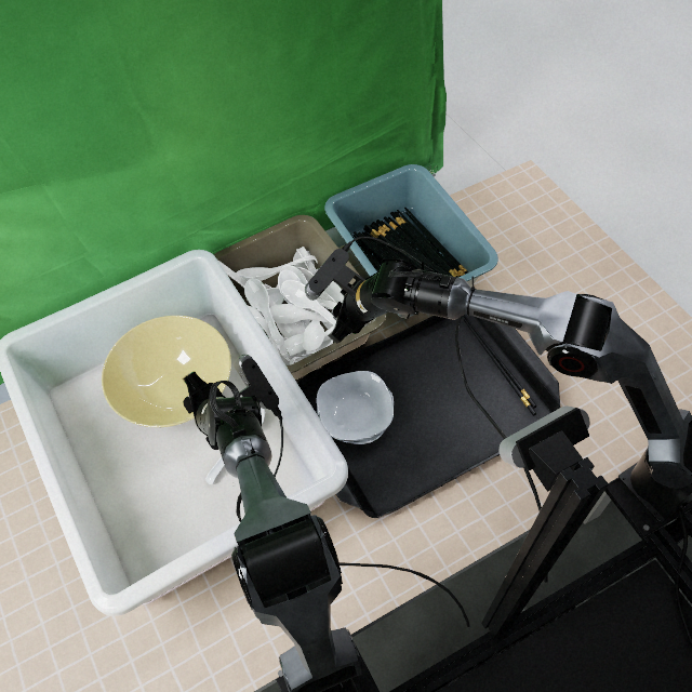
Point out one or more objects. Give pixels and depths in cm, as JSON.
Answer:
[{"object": "blue box", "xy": [408, 181], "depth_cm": 151.0}, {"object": "white bowl", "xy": [351, 415], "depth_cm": 128.9}, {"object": "white spoon", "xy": [251, 291], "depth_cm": 139.5}]

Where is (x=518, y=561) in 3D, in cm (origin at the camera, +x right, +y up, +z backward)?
(19.9, -24.9, -86.9)

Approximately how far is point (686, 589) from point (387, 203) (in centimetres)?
87.4

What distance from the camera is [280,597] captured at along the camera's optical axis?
0.765 metres

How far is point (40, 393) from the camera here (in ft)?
4.245

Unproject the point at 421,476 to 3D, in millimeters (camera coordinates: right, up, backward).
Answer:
(124, -214, -1239)

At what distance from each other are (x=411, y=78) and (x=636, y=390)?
2.265 ft

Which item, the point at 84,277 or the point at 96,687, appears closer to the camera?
the point at 96,687

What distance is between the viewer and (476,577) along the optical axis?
6.200ft

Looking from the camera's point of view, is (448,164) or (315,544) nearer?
(315,544)

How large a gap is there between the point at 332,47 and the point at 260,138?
18.8 cm

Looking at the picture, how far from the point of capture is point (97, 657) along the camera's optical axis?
1.109 metres

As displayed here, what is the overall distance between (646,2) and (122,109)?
1455 mm

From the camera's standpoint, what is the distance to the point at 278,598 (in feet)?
2.505

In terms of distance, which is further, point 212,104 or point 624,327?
point 212,104

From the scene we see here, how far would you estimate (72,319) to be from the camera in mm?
1268

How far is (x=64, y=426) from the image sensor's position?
131.0cm

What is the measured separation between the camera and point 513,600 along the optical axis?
3.135 ft
